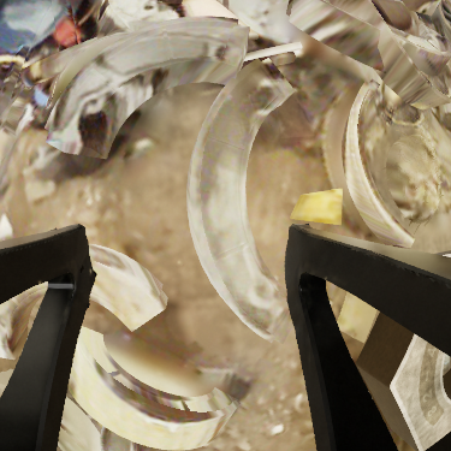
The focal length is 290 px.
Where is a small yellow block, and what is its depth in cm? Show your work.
Pixel: (315, 207)
Edges: (315, 222), (317, 192)
Span in the image = √((317 - 315)² + (222 - 192)²) = 30 px
Physical span ≈ 1.7 cm
Depth = focal length · physical span / span in the image = 290 · 1.7 / 30 = 16.4 cm
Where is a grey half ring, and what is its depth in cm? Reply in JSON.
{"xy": [250, 278], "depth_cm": 13.6}
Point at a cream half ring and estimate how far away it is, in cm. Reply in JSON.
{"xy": [173, 414], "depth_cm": 10.7}
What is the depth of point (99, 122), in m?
0.13
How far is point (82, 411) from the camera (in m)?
0.15
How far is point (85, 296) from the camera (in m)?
0.07
